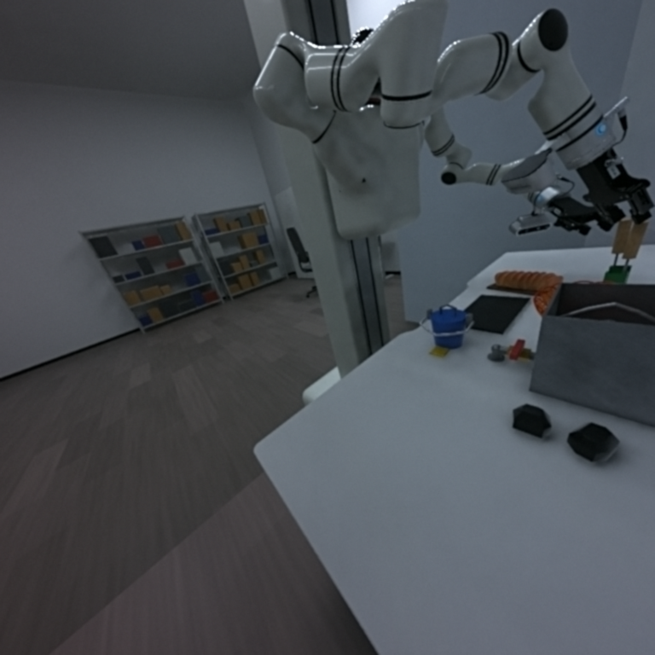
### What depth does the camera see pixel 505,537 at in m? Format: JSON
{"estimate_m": 0.199}

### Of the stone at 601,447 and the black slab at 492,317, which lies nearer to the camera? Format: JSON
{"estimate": "stone"}

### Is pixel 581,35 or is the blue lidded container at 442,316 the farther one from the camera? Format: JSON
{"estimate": "pixel 581,35"}

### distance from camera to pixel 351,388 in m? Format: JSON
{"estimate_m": 0.419}

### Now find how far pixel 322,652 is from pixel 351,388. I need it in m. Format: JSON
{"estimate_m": 0.790}

